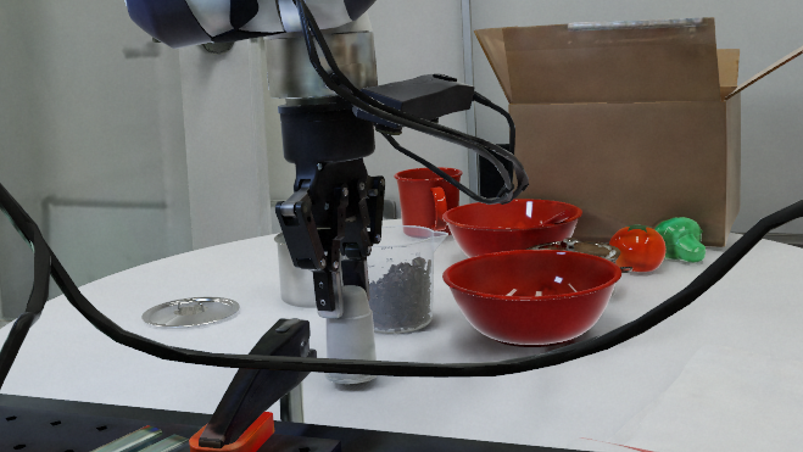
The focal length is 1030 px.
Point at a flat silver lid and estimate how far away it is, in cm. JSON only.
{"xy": [184, 310], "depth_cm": 106.5}
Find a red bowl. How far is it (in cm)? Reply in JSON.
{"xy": [545, 288], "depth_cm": 100.4}
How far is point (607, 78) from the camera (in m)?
1.220
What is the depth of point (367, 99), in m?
0.656
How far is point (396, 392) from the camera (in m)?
0.823
